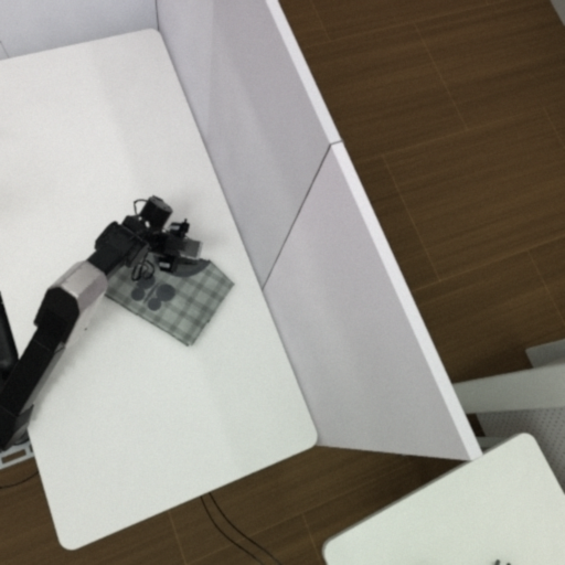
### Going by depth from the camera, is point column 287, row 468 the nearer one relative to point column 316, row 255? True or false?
False.

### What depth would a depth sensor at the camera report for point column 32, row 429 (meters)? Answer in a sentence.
It's 1.19 metres away.

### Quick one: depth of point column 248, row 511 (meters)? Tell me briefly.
1.91 metres from the camera.

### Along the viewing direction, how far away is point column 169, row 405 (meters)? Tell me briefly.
Approximately 1.25 metres.

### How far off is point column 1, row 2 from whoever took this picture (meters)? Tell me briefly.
Around 1.26 metres.

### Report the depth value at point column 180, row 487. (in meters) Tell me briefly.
Roughly 1.21 metres.

